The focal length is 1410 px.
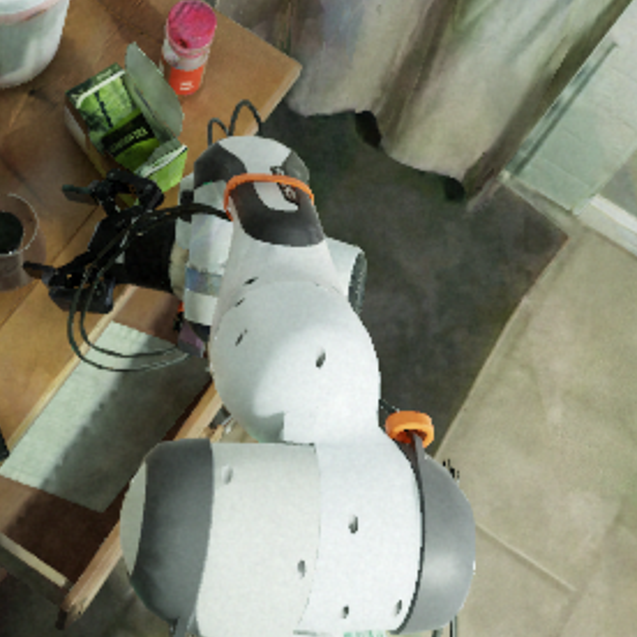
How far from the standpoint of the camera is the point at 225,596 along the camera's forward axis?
831 millimetres

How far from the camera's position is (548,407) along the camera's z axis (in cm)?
257.6

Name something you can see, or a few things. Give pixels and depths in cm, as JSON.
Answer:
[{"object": "green tea box", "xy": [109, 144], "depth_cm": 154.7}]

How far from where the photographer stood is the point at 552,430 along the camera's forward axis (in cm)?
256.2

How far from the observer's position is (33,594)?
2.29 m

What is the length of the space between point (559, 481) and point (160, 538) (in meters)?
1.80

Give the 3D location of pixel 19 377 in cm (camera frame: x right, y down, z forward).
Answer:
(-31.6, 6.2, 149.3)

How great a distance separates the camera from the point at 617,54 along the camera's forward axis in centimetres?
228.1

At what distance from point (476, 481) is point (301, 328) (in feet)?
5.45

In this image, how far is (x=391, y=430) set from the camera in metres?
0.90

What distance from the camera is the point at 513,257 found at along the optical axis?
2.66m

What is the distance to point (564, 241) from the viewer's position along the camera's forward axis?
8.834 feet

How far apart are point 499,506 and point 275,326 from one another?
166.4cm

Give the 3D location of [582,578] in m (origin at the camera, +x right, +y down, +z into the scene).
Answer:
(0.451, 0.442, 2.478)
